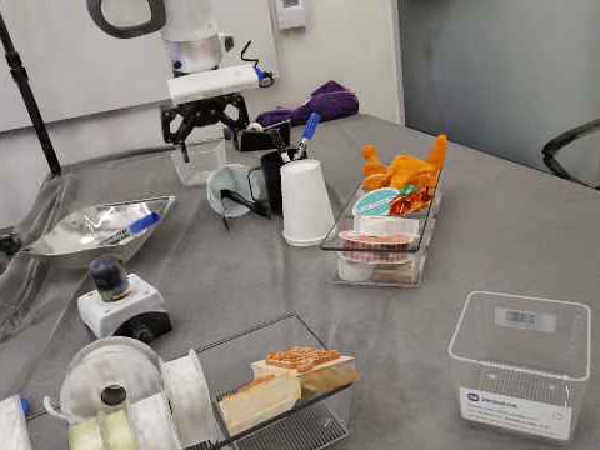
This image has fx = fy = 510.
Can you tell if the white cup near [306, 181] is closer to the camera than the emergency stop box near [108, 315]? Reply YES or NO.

NO.

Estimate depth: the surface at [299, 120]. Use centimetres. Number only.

152

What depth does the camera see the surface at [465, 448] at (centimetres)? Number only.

41

